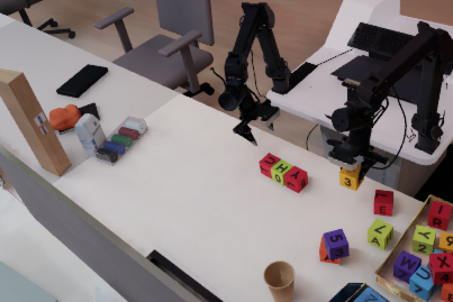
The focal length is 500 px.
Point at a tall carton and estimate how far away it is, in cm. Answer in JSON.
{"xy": [36, 120], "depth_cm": 158.6}
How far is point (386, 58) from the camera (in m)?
1.965
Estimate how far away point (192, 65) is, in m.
2.569
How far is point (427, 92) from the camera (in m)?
1.419
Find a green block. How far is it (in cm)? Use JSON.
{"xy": [420, 237], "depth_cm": 126.5}
